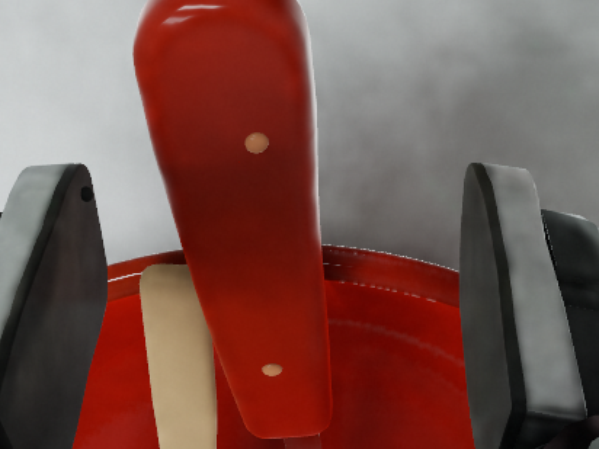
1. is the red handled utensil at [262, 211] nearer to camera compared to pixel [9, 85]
Yes
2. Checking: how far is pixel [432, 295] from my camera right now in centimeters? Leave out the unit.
15.6
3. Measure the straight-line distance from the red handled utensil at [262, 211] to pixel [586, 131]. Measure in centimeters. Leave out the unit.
9.7
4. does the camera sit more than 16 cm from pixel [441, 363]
Yes
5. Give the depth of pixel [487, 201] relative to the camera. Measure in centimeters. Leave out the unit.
11.3
